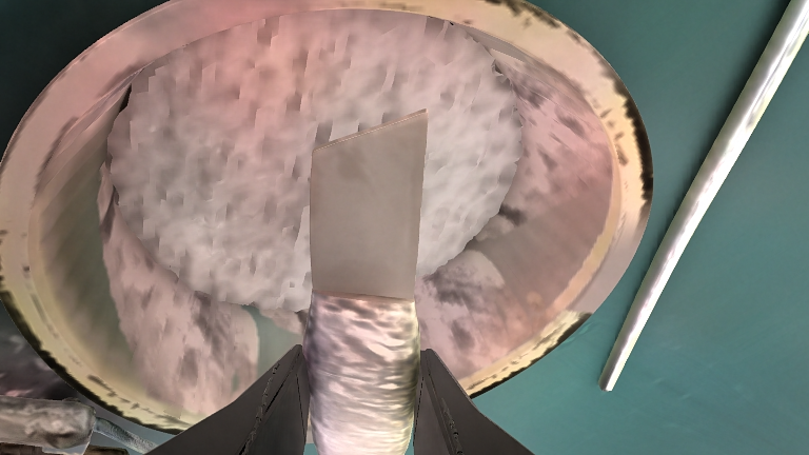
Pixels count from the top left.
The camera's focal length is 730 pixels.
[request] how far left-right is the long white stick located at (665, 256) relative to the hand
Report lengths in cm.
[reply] About 9.1 centimetres to the right.
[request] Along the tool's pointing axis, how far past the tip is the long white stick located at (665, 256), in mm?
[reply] I'd say 78 millimetres.
